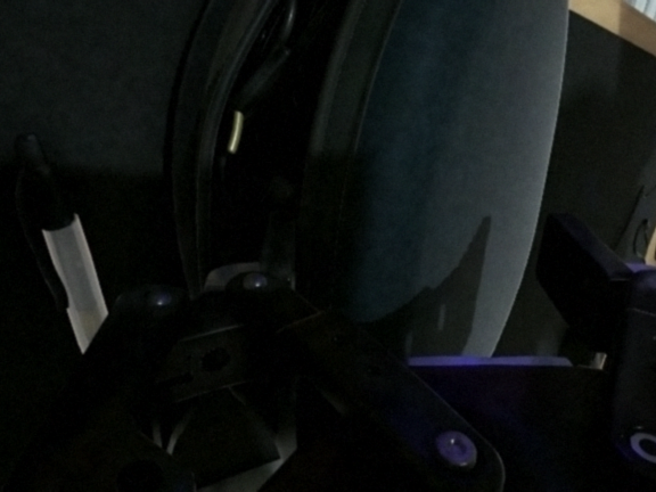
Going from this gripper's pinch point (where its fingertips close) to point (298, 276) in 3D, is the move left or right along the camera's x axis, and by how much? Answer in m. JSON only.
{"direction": "left", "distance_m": 0.034}

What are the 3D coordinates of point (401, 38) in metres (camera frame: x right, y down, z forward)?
(0.017, -0.047, 0.129)

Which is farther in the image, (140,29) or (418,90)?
(140,29)

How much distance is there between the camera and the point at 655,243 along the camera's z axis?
71.9 cm

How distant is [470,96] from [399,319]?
0.059 m

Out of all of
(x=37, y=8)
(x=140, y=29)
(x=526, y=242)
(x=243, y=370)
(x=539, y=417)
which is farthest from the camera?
(x=526, y=242)

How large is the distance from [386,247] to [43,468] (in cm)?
8.6

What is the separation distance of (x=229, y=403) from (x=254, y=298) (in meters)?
0.163

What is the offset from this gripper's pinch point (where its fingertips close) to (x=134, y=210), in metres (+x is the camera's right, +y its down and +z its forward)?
(-0.091, -0.008, 0.021)

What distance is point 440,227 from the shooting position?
152 mm

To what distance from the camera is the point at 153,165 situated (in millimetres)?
191

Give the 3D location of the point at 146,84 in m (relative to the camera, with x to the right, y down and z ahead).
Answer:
(-0.057, -0.050, 0.179)

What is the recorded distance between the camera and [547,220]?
0.531ft

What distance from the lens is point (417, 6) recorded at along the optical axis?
130 millimetres

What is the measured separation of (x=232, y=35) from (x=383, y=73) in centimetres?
5.4

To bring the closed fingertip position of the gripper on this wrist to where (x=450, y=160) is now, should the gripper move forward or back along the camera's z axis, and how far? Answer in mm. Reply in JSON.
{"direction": "back", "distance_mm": 28}

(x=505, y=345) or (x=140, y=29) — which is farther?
(x=505, y=345)

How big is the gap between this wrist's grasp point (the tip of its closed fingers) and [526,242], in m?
0.103

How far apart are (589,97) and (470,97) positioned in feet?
1.047

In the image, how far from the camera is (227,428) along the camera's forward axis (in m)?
0.266

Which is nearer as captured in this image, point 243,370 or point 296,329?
point 296,329

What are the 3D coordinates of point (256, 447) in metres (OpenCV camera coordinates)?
(-0.036, 0.101, 0.288)

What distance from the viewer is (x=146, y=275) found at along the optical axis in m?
0.205

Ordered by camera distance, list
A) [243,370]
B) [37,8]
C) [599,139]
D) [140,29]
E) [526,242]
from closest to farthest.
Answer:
[243,370] < [37,8] < [140,29] < [526,242] < [599,139]

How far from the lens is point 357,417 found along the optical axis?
8.2cm

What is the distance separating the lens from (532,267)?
0.455 metres

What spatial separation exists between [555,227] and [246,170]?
0.356ft
